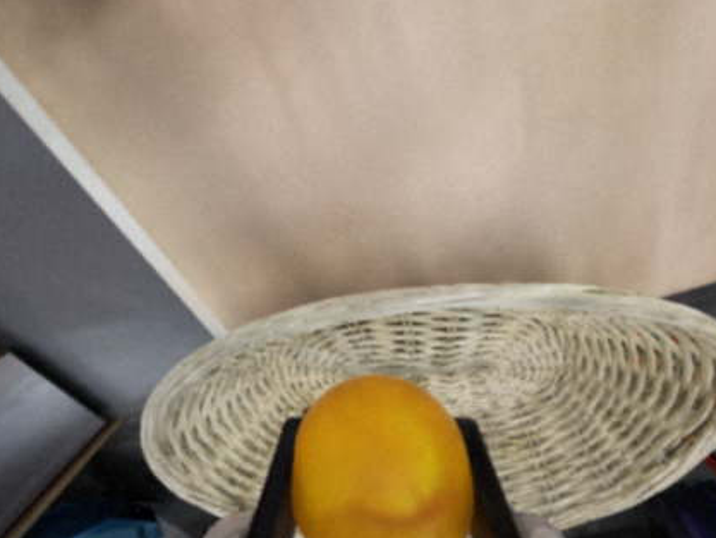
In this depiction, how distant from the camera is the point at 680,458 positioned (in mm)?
111

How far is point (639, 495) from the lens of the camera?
0.119m

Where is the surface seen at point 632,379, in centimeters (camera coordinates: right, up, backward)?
(13.6, -5.4, -11.9)

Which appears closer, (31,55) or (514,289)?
(514,289)

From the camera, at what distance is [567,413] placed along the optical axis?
0.475ft

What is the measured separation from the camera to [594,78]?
0.089 m

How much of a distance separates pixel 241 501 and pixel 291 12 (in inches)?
8.17

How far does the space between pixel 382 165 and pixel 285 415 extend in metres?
0.147

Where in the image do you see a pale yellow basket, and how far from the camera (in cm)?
[632,404], 12.3 cm

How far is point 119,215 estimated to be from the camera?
123mm

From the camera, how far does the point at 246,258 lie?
0.425ft

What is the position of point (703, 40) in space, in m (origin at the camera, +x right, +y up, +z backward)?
(0.119, 0.079, -0.082)

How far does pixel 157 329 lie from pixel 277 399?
165.2 centimetres

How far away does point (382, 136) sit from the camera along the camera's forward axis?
0.336 ft

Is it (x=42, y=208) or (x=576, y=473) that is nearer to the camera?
(x=576, y=473)

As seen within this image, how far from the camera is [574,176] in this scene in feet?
0.341

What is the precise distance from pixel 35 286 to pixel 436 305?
201.0cm

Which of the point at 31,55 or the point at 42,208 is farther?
the point at 42,208
